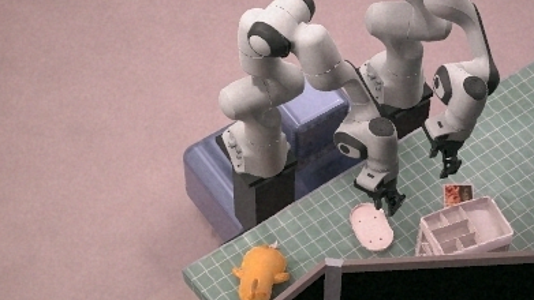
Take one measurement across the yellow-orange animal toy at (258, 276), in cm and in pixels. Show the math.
True size ≈ 17.1 cm
Opposite edges: (240, 297), (279, 253)
Size in the image = √((279 - 240)² + (297 - 253)²) = 59 px
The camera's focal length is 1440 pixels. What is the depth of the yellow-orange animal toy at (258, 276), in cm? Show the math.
Distance = focal length × true size / size in the image = 1440 × 17.1 / 59 = 417.4 cm
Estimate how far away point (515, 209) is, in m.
4.27
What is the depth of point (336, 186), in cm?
431.0
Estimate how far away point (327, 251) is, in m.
4.18
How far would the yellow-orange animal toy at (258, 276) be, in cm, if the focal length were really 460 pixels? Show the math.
Distance = focal length × true size / size in the image = 460 × 17.1 / 59 = 133.3 cm
